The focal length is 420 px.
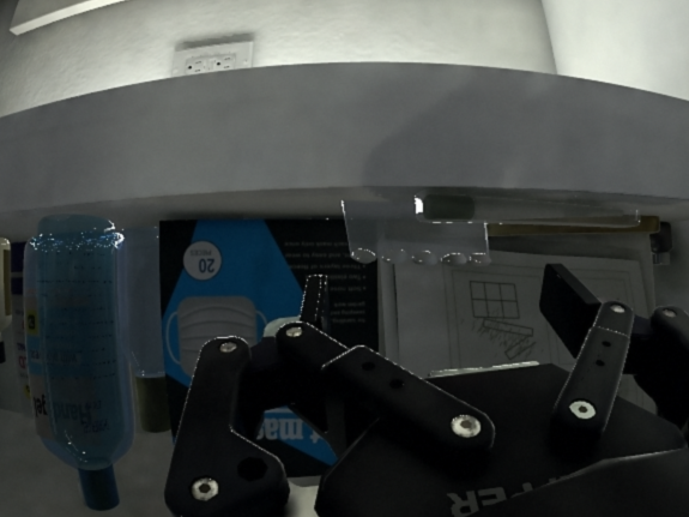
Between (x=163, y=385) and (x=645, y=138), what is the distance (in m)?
0.321

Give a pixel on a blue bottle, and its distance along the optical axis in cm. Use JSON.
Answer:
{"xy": [84, 361], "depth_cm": 19.6}

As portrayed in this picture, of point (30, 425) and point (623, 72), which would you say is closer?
point (623, 72)

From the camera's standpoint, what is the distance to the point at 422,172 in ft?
0.554

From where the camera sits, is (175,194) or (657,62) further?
(657,62)

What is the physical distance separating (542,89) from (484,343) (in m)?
0.144

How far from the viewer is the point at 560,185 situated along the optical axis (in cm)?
16.7

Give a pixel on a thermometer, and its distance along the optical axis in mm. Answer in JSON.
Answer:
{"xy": [598, 215], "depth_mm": 190}

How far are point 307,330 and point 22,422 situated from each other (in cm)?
58.2

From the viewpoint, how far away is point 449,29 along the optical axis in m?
0.486

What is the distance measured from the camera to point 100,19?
50.2cm

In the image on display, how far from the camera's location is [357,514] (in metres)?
0.064

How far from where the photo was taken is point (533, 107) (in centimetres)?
16.9

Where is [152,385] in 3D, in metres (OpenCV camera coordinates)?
(-0.128, 0.084, 0.254)

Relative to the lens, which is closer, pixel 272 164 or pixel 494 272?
pixel 272 164

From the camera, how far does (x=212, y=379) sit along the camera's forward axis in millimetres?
97

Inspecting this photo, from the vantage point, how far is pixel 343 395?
0.307 feet

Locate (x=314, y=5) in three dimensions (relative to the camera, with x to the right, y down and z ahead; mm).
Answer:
(-40, -335, 492)

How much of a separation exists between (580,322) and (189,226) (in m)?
0.203
